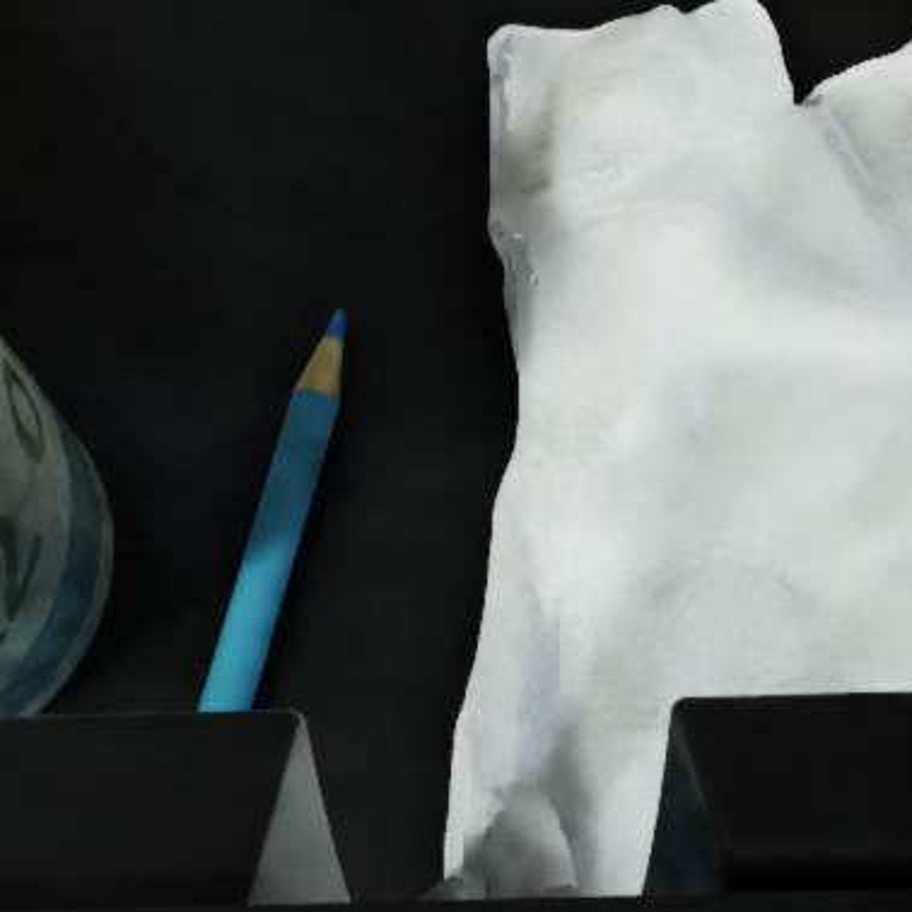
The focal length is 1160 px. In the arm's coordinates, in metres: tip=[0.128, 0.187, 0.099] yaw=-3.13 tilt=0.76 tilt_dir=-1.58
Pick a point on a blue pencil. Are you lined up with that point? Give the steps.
Blue pencil: at (278, 495)
Going straight down, the gripper lands at: (499, 892)
Offset right in the picture ≈ -0.031 m
Offset up in the picture ≈ 0.056 m
Picture right, in the arm's axes = (cos(yaw), sin(yaw)) = (cos(-3.13), sin(-3.13)) = (-1.000, -0.012)
Picture up, in the arm's axes = (-sin(yaw), cos(yaw)) = (0.012, -1.000)
Move = offset right × picture right + offset up × picture up = -0.031 × (-1.000, -0.012) + 0.056 × (0.012, -1.000) = (0.032, -0.056) m
Goal = tip + move = (0.128, 0.187) + (0.032, -0.056) = (0.160, 0.131) m
Length of the move = √(0.032² + (-0.056)²) = 0.064 m
Lined up (within 0.02 m)? 0.064 ≥ 0.02, so no
